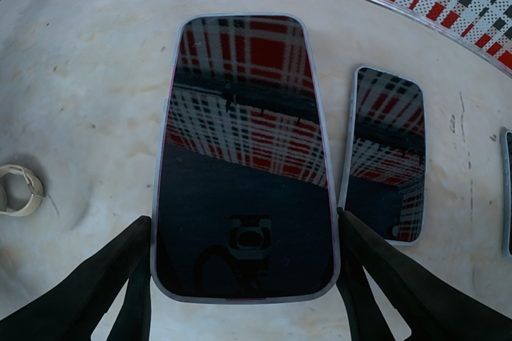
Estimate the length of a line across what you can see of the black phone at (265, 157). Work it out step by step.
Real span: about 7.0 cm
Endpoints: (161, 157), (325, 157)
Span in the image = 325 - 161 = 164 px
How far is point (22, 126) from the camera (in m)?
0.191
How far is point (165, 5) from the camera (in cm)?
24.6
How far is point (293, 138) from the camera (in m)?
0.109
